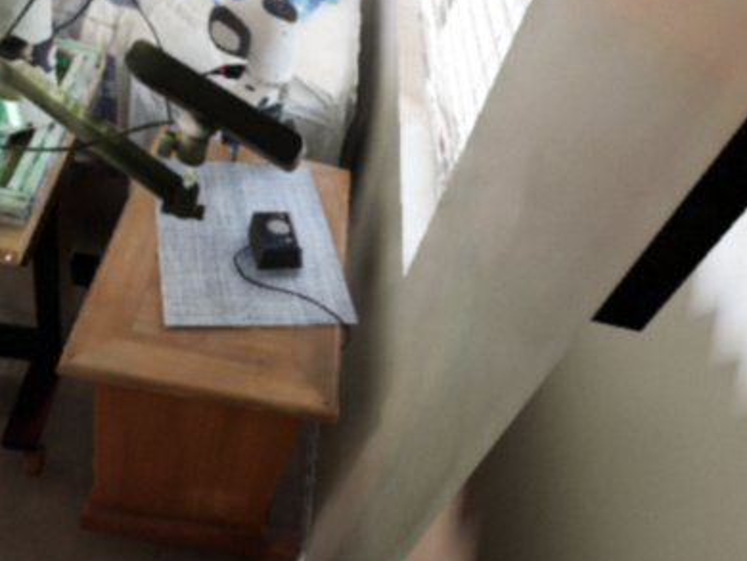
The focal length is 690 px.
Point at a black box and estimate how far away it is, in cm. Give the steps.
Pixel: (272, 236)
Opposite edges: (274, 213), (274, 269)
Size in the image = 269 - 213 = 56 px
Physical size ≈ 10.6 cm
Depth = focal length * physical size / size in the image = 690 * 10.6 / 56 = 130.6 cm
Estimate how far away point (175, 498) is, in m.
1.364
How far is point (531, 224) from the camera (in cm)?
66.9
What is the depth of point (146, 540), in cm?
149.0
